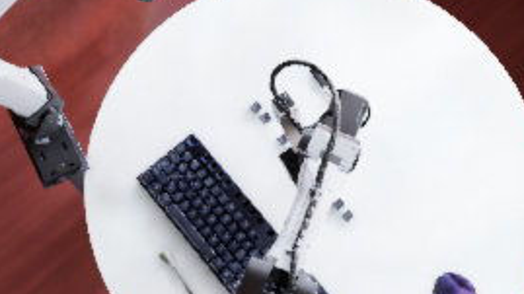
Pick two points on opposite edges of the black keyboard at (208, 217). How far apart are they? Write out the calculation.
Actual span ≈ 12.6 cm
Opposite edges: (185, 237), (242, 190)
Apparent span = √((242 − 185)² + (237 − 190)²) = 74 px
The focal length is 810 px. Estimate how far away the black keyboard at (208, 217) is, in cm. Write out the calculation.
Distance = focal length × actual span ÷ apparent span = 810 × 12.6 ÷ 74 = 137.9 cm
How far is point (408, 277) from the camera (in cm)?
138.6
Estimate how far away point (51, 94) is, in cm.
126.1
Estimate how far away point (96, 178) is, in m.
1.404
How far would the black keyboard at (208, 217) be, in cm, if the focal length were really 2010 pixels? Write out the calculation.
Distance = focal length × actual span ÷ apparent span = 2010 × 12.6 ÷ 74 = 342.2 cm
